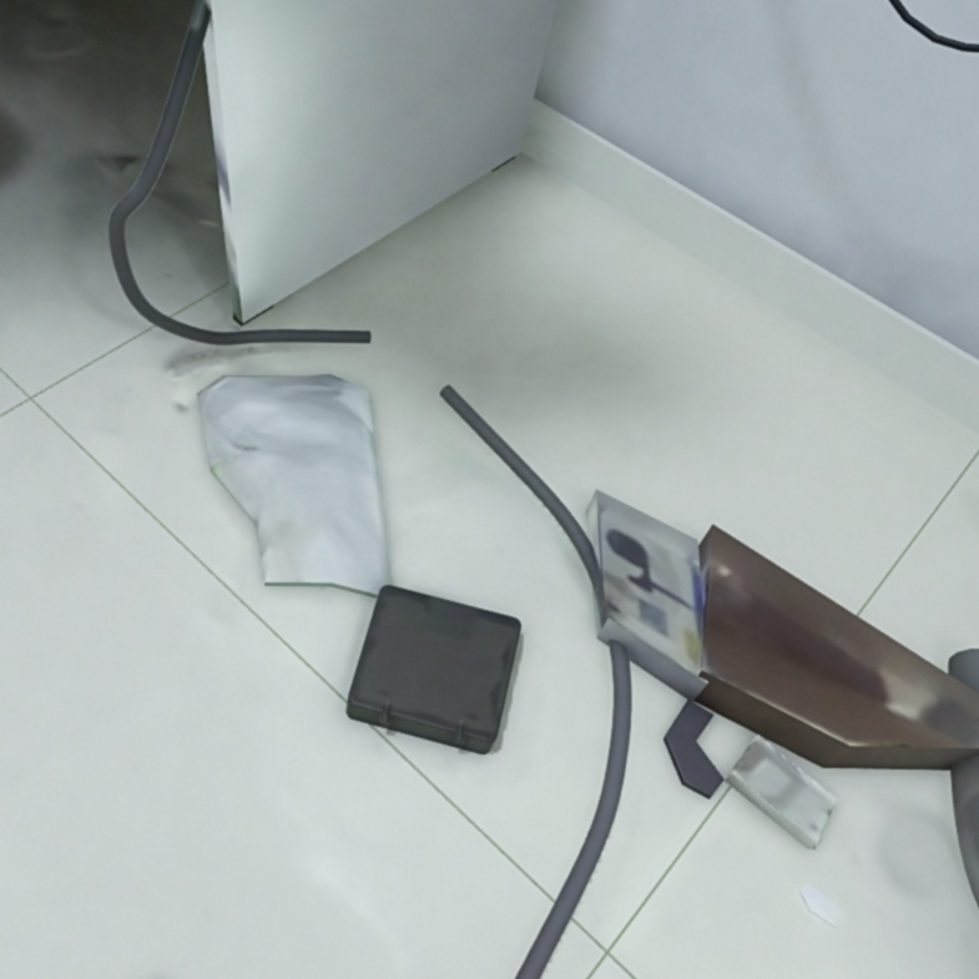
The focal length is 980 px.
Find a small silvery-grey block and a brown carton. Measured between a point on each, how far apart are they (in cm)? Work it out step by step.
Small silvery-grey block: pixel (750, 778), depth ≈ 76.8 cm
Brown carton: pixel (771, 637), depth ≈ 81.0 cm
Difference across the image ≈ 10.9 cm
Depth difference = 81.0 - 76.8 = 4.2 cm
Straight-line distance = √(difference across the image² + depth difference²) = √(10.9² + 4.2²) = 11.7 cm
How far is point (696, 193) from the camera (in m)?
1.130
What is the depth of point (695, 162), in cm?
111.0
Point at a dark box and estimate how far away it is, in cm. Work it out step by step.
Pixel: (418, 680)
Edge pixels: (361, 649), (507, 688)
Size in pixels = √((507 - 361)² + (688 - 649)²) = 151 px
Physical size ≈ 12.1 cm
Distance = focal length · physical size / size in pixels = 980 · 12.1 / 151 = 78.5 cm
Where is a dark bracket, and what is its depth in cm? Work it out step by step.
Pixel: (694, 772)
Edge pixels: (685, 703), (699, 794)
Size in pixels = √((699 - 685)² + (794 - 703)²) = 92 px
Physical size ≈ 7.5 cm
Distance = focal length · physical size / size in pixels = 980 · 7.5 / 92 = 79.9 cm
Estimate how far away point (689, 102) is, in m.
1.074
